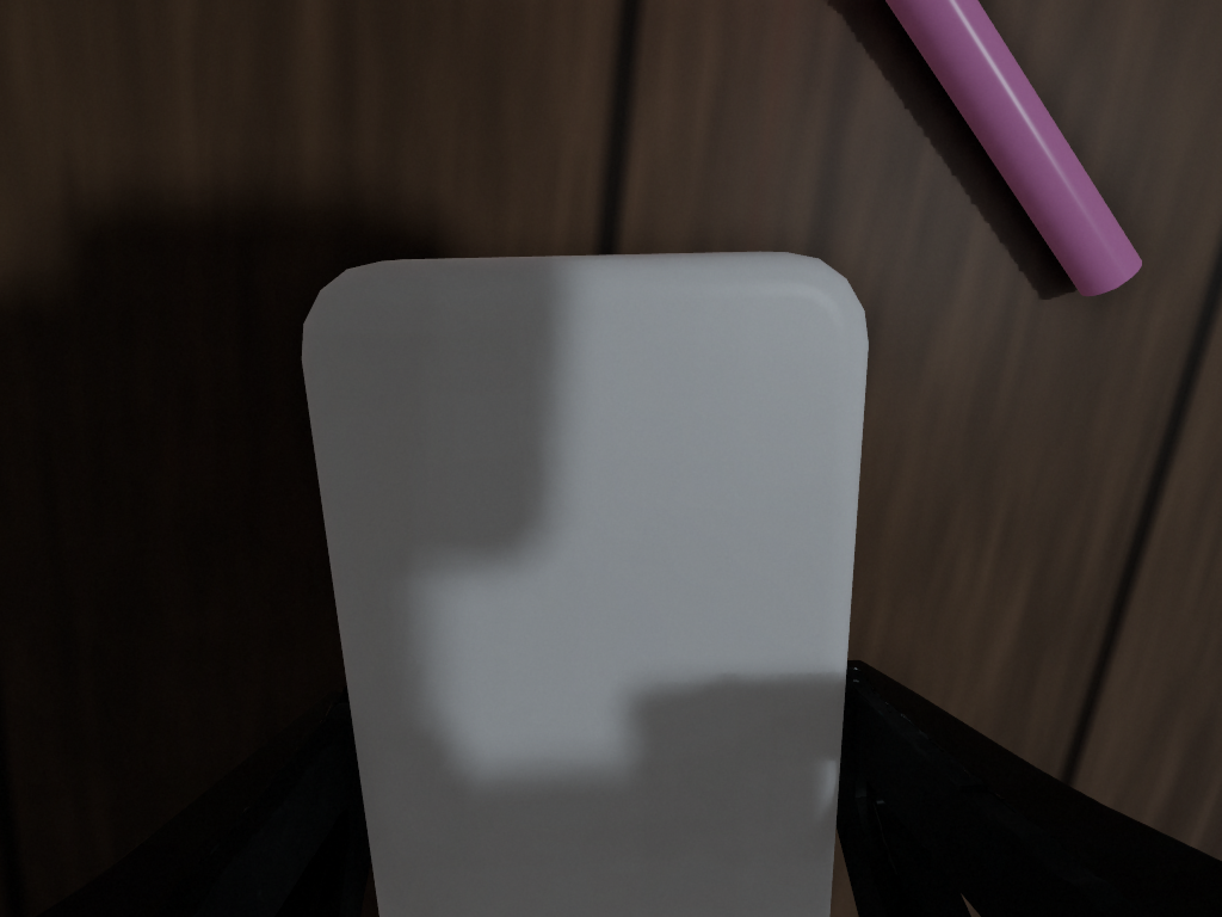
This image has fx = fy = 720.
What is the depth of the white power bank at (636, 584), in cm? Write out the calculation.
Actual size ~ 5.7 cm
Edges: (333, 584), (851, 584)
Size in the image = 851 - 333 = 518 px
Distance = focal length * actual size / size in the image = 720 * 5.7 / 518 = 7.9 cm
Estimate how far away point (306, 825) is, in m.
0.070
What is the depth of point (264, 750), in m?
0.075
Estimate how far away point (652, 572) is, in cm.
7.9
